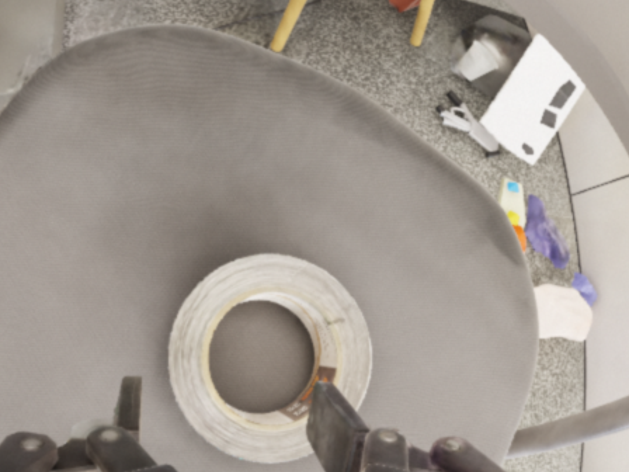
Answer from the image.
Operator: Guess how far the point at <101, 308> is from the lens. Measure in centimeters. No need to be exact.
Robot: 30 cm
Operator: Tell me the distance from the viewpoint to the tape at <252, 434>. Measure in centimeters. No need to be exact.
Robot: 27 cm
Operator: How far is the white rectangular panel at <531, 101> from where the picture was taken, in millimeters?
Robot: 1293 mm
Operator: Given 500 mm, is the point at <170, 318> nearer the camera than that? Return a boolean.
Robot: true
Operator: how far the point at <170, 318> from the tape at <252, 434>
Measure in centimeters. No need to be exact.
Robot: 10 cm
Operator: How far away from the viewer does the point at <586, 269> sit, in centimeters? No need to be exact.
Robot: 143 cm
